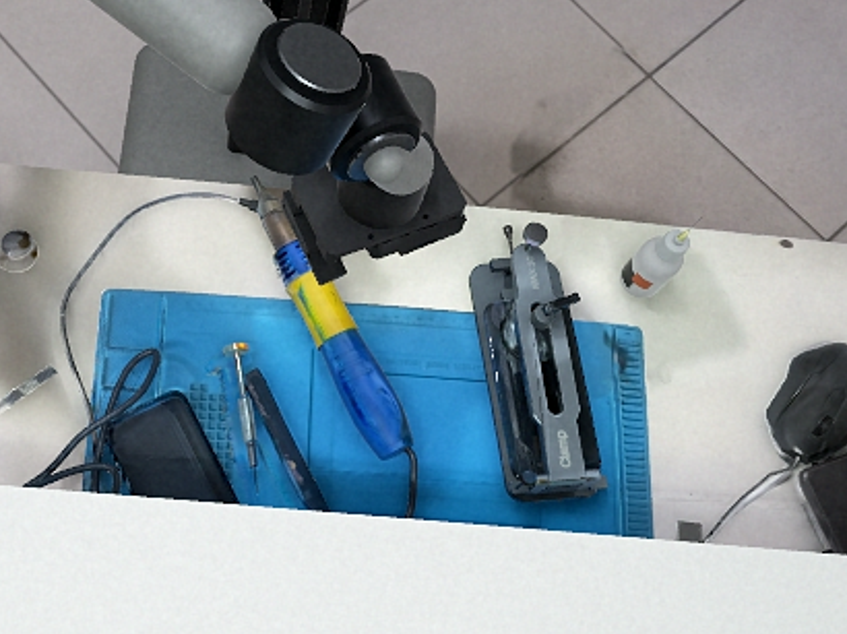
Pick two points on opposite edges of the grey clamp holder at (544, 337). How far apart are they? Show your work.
Actual size: about 6.9 cm
Opposite edges: (485, 372), (570, 357)
Size in the image = sqrt((570 - 485)^2 + (372 - 357)^2) = 86 px
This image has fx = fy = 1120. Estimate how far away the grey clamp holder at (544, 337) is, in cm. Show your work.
Distance from the camera = focal length * actual size / size in the image = 1120 * 6.9 / 86 = 89.9 cm
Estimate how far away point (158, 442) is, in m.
0.878
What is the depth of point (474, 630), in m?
0.629
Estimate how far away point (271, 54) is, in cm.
56.2
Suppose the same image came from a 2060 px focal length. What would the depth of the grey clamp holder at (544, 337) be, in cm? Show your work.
Distance from the camera = focal length * actual size / size in the image = 2060 * 6.9 / 86 = 165.3 cm
